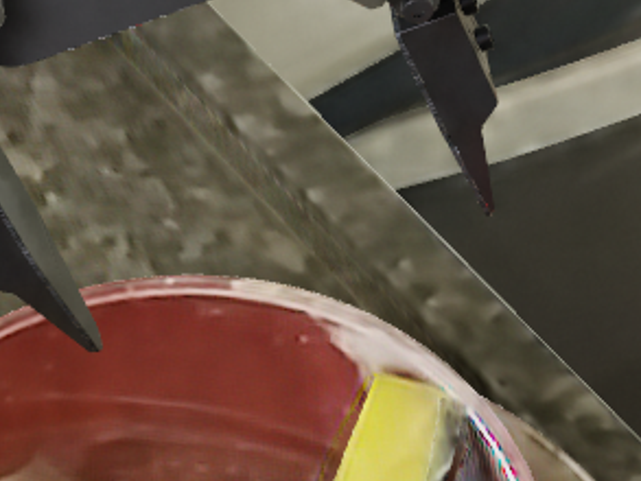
Input: Measure the spot at pixel (357, 390) to the spot at pixel (552, 90), straight line. Use centimeters. Round it. Say it as you would aloud.
Output: forty-one centimetres
Input: How much further from the lens than the spot at pixel (359, 464) is the spot at pixel (552, 90) in centimeters? Round it. Say it as you would aloud.
Output: forty-three centimetres
Input: Along the viewing direction, how far away is the spot at pixel (589, 147) in centimeters? Round it. Say it as you would aloud.
Output: one hundred thirty-four centimetres
Input: From the camera, how far is the spot at pixel (232, 335) in centimeters? Round it. Say it as you would aloud.
Output: eighty-five centimetres
Input: Not the pixel distance, the real one: how far is the spot at pixel (359, 464) from the spot at pixel (232, 335) in centimeters? Round it. Say it as you would aloud.
Output: five centimetres
Input: So how far away from us is the spot at pixel (99, 320) in this picture in centimeters? Round it. Say it as you would aloud.
Output: eighty-five centimetres
Input: How far does the camera sit from the spot at pixel (436, 167) in centimeters? Round it. Say it as you would aloud.
Output: one hundred twenty-five centimetres
